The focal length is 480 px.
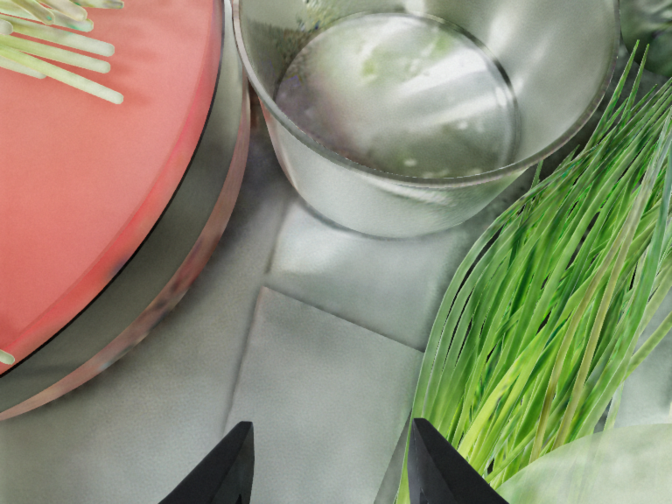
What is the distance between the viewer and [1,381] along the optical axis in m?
0.21

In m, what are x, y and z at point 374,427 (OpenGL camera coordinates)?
(0.024, -0.110, -0.301)

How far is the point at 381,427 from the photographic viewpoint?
0.987 feet

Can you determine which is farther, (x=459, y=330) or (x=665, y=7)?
(x=665, y=7)

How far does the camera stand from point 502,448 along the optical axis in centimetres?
27.9

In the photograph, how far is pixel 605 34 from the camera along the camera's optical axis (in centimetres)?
24.6

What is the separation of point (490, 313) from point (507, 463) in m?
0.09

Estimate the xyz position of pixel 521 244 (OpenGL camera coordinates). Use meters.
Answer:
(0.123, 0.005, -0.318)

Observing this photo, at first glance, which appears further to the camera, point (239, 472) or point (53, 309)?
point (53, 309)

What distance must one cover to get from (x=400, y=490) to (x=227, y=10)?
29.2cm

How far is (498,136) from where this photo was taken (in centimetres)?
35.0

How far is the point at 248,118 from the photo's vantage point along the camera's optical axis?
0.34 m

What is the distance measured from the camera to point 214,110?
0.25 m

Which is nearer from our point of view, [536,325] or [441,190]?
[441,190]

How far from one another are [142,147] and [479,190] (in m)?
0.17

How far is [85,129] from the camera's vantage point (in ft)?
0.70

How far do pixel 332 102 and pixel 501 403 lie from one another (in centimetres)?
23.3
